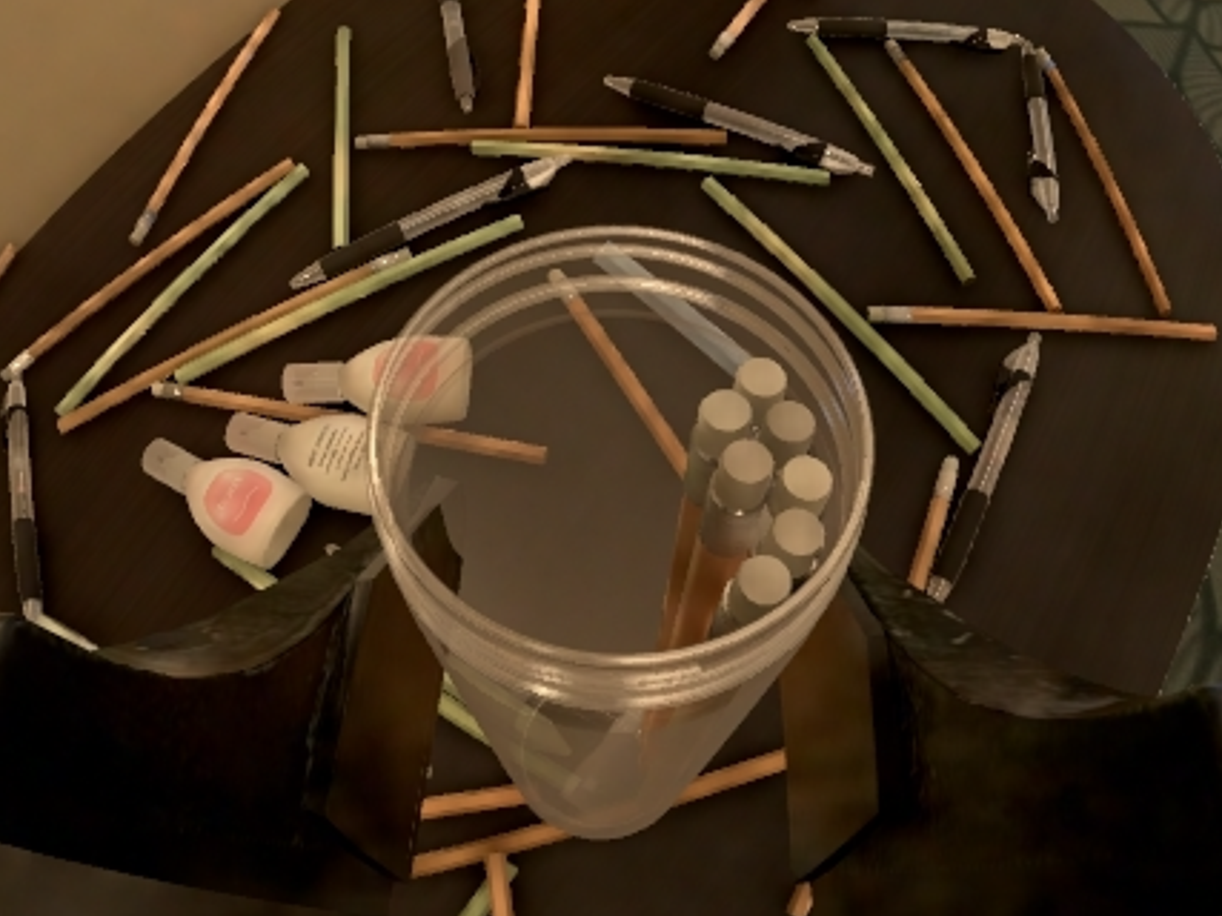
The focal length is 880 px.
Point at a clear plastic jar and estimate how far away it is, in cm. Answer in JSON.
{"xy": [545, 479], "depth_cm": 15.9}
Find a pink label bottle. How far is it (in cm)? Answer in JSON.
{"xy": [261, 516], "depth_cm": 32.8}
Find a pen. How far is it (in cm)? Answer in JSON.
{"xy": [954, 556], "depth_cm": 31.1}
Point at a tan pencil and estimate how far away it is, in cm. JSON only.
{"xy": [181, 161], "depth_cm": 42.5}
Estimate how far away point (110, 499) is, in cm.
36.1
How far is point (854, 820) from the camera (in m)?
0.093
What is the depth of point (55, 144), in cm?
41.4
